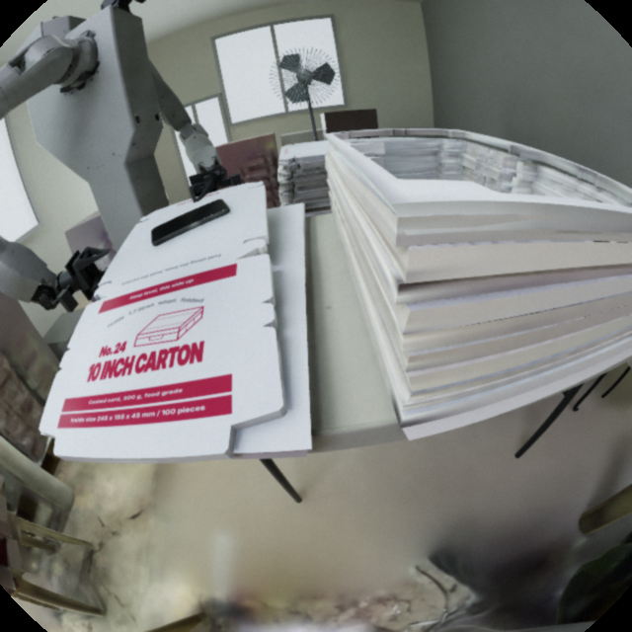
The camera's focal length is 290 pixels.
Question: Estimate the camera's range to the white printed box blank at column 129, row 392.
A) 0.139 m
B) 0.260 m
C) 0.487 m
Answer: B

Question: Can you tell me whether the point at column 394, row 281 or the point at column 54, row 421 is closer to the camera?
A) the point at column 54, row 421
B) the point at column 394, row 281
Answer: B

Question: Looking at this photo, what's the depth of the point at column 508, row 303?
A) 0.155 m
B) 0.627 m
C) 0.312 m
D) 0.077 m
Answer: A

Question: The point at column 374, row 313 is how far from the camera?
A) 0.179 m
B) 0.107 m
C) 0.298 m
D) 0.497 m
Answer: C

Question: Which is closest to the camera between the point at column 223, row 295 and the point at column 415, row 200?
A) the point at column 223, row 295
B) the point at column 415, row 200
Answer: B

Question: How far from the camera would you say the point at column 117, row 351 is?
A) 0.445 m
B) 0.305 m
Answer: B

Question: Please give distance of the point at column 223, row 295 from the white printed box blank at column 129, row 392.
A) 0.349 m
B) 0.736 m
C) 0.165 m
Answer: C

